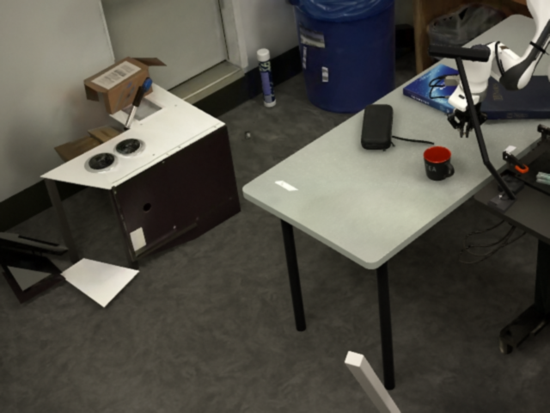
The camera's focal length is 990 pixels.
Question: How far off is the black zippered case seen at (378,138) from whoever took this picture? Answer in a sentence.
Answer: The z-distance from the camera to the black zippered case seen at (378,138) is 3.41 m.

Question: How far off is pixel (439,352) from whoever took this picture? Answer in a sentence.
Answer: The z-distance from the camera to pixel (439,352) is 3.66 m.

Question: How far off is pixel (449,194) from whoever took this picture? Answer in a sentence.
Answer: The z-distance from the camera to pixel (449,194) is 3.20 m.

Question: How far off is pixel (368,265) from whoever took this picture? Answer in a sentence.
Answer: The z-distance from the camera to pixel (368,265) is 3.00 m.

Question: How far off is pixel (290,315) from whoever took this picture? Answer in a sentence.
Answer: The z-distance from the camera to pixel (290,315) is 3.90 m.

